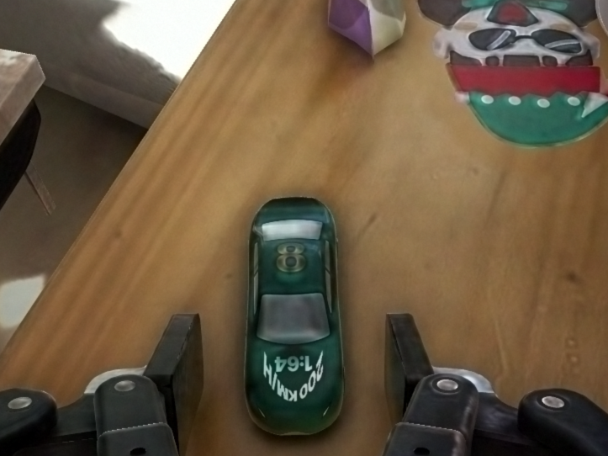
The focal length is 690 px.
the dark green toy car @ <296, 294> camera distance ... 18 centimeters.
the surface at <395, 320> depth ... 17 centimeters.
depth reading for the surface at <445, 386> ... 13 centimeters.
